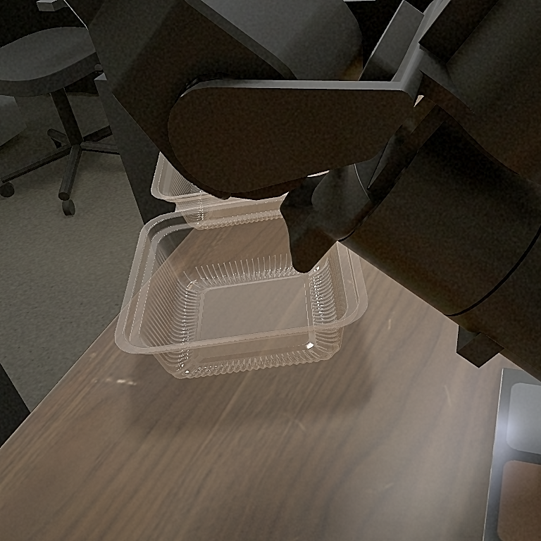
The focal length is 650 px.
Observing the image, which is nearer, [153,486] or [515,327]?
[515,327]

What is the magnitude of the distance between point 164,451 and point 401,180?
0.659 ft

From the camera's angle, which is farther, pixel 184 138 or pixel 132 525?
pixel 132 525

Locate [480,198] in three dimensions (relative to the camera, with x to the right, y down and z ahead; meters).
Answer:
(0.064, -0.022, 0.198)

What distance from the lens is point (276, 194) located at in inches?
8.36

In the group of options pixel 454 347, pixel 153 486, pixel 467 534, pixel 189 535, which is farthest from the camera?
pixel 454 347

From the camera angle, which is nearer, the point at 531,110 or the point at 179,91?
the point at 531,110

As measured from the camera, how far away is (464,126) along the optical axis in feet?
0.579

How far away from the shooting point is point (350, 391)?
0.338 metres

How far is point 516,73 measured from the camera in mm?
163

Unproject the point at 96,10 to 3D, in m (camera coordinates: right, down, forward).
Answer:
(-0.053, -0.080, 0.199)

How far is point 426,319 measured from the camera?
0.370 m

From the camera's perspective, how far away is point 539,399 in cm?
29.8

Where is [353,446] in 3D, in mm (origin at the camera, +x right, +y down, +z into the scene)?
(40, 85, 312)

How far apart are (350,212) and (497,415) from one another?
5.70 inches

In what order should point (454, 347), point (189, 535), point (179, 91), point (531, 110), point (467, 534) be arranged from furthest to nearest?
point (454, 347) > point (189, 535) > point (467, 534) > point (179, 91) > point (531, 110)

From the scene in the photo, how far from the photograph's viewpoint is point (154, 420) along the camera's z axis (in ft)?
1.132

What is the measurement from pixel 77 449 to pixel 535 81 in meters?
0.281

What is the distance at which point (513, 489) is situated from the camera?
0.266 metres

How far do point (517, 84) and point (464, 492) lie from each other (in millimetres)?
189

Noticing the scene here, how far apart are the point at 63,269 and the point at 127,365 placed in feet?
5.746

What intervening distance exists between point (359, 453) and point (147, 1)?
21.9 cm

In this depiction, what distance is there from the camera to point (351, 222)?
208 millimetres
